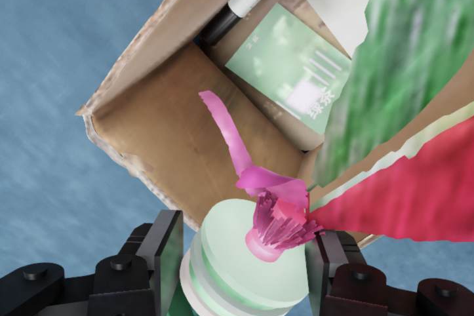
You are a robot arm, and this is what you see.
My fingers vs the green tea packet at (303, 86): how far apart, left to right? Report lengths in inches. 1.5 in to the right.
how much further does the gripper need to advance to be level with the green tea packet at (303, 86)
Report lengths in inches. 8.2 in.
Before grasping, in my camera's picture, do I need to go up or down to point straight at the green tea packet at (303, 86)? Up.
